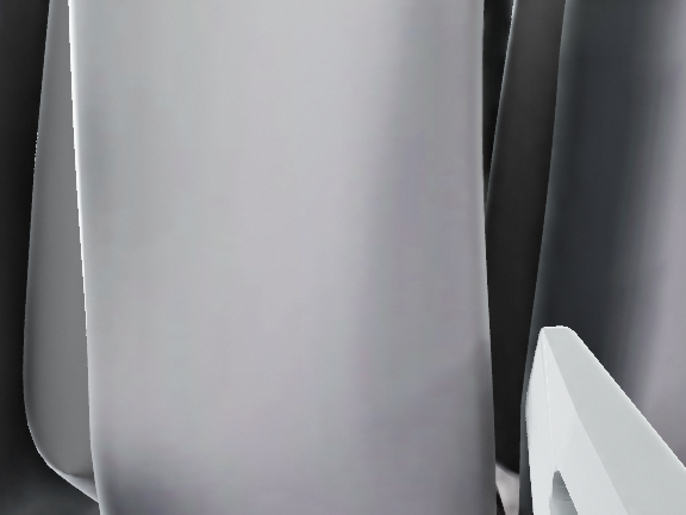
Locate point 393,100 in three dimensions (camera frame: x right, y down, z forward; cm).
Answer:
(0.5, -1.6, 10.8)

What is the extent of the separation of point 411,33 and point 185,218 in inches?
1.17

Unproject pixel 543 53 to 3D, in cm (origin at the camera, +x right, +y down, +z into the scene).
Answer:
(3.6, -3.7, 19.0)

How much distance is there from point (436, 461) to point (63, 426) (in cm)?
10.1

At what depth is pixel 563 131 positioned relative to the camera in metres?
0.163

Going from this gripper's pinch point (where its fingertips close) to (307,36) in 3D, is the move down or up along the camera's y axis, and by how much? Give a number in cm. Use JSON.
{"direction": "up", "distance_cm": 3.4}

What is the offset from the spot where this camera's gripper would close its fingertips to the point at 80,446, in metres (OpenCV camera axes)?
(-0.035, 0.023, 0.076)

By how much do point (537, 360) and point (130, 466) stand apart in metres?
0.045

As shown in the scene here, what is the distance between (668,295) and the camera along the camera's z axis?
5.53 inches

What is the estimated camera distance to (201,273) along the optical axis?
0.351 feet

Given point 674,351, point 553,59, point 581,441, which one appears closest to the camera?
point 581,441

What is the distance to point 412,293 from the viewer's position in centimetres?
11.0

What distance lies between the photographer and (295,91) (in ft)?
0.350

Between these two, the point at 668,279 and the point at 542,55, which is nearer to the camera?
the point at 668,279

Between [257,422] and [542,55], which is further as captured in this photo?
[542,55]

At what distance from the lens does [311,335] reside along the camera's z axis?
0.356 ft

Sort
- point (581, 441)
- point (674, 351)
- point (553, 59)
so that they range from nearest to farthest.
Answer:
point (581, 441) → point (674, 351) → point (553, 59)

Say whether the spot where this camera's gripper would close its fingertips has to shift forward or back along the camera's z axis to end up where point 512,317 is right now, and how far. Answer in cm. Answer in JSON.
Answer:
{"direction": "forward", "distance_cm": 7.8}

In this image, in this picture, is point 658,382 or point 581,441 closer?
point 581,441

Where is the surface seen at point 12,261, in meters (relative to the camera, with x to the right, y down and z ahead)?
(-0.060, 0.001, 0.193)

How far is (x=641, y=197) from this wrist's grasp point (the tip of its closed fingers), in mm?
63

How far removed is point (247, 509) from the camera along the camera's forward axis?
0.112 metres

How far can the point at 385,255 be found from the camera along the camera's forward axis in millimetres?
109

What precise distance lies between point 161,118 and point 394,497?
0.047 meters

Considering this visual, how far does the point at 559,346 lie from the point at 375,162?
0.086ft

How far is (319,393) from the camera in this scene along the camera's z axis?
0.109 metres
